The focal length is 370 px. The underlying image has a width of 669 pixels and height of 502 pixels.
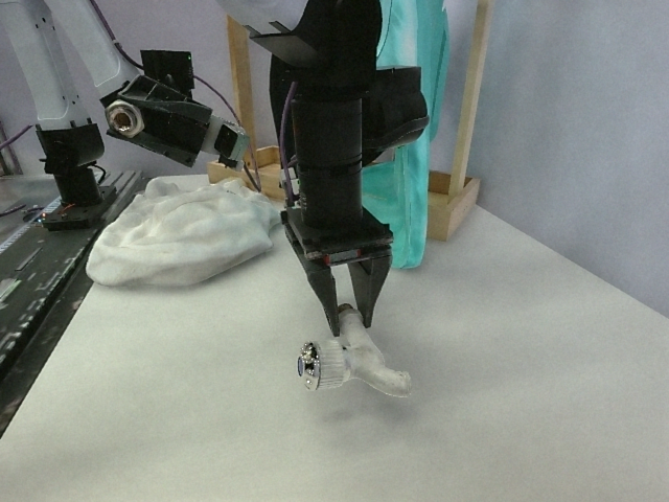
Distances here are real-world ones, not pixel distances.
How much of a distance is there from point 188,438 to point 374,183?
54.8cm

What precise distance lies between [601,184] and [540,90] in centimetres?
19.7

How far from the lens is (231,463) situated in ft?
0.919

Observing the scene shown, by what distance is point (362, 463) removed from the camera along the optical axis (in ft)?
0.924

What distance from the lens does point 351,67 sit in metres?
0.251

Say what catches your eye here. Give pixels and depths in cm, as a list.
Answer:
- wooden clothes rack [453,202]: 64.3 cm
- white towel [223,229]: 51.9 cm

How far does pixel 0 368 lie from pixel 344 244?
36.6 cm

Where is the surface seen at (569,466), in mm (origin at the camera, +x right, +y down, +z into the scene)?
(181, 167, 282)

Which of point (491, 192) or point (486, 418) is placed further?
point (491, 192)

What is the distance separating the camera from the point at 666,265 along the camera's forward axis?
1.491 feet

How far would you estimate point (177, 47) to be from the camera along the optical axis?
887 mm

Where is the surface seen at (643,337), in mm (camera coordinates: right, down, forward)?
(353, 98, 417)

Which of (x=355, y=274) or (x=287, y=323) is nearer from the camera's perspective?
(x=355, y=274)

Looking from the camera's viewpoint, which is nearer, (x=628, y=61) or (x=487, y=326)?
(x=487, y=326)

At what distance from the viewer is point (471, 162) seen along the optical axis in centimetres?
81.1

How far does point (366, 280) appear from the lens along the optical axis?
0.331 metres

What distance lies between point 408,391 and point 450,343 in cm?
13.7

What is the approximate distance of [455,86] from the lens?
2.763 feet
